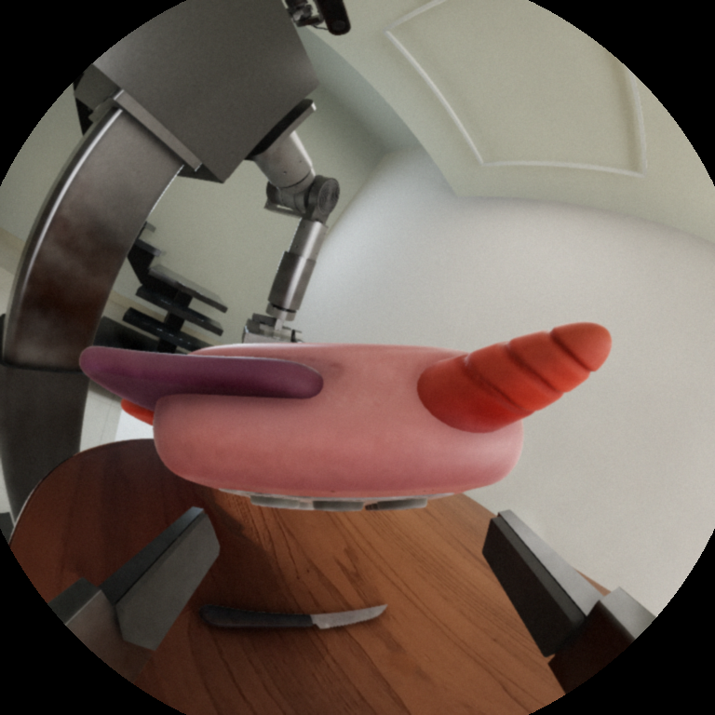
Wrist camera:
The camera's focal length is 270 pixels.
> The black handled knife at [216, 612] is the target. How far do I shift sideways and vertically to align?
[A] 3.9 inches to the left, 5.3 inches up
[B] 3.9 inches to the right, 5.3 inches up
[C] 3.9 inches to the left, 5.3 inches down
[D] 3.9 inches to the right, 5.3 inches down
C
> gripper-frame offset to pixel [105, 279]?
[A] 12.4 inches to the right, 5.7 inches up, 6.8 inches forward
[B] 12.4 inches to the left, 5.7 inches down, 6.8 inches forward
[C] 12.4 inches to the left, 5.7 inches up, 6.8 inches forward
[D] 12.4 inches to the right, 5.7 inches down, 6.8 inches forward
C
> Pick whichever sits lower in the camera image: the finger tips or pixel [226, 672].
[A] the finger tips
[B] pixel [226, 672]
B
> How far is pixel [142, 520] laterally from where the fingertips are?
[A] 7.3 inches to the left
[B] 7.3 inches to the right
A
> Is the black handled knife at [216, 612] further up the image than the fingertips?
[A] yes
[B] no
B
